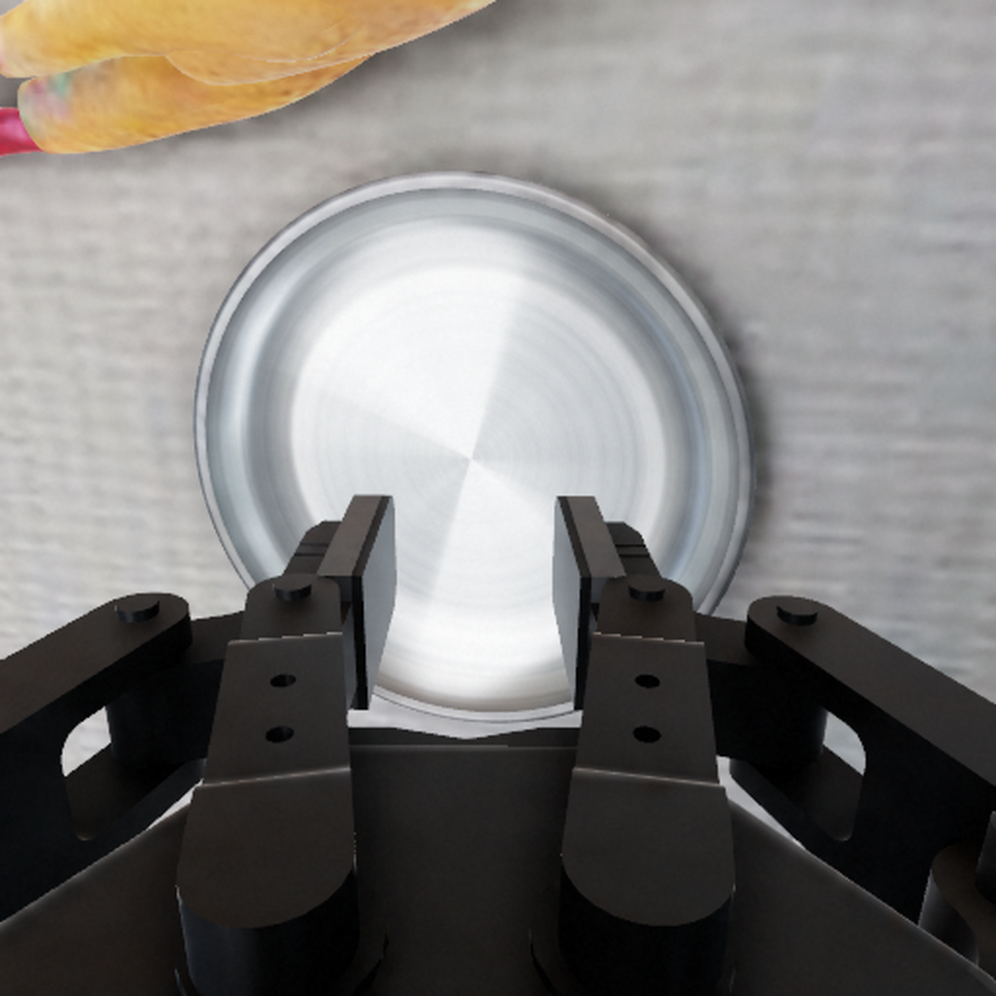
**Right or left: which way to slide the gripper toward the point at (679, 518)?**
Right, I think.

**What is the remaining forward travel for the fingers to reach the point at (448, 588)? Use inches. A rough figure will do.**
About 3 inches, forward only.

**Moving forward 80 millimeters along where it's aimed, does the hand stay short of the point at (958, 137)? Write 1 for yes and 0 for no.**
0

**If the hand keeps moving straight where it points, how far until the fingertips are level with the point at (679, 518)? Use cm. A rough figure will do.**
About 6 centimeters.

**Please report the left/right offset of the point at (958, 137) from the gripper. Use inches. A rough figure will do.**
4 inches to the right, approximately.

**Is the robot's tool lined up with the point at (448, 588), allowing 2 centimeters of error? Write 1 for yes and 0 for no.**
0

